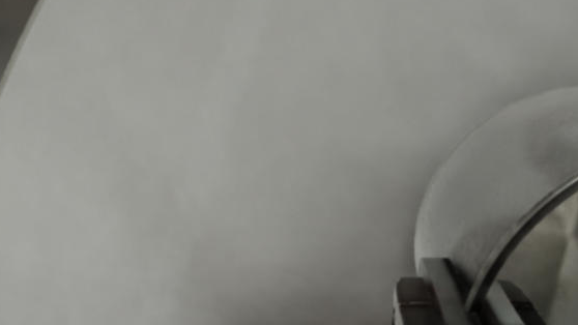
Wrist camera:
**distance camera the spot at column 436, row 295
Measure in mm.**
approximately 142 mm

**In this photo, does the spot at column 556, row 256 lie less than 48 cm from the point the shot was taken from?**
yes

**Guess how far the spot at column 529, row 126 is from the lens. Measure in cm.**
approximately 16.8 cm

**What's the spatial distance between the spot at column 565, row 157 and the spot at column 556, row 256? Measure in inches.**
approximately 2.7 in

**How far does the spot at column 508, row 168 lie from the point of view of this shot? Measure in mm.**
approximately 157 mm

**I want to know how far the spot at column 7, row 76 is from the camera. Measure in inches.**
approximately 9.3 in

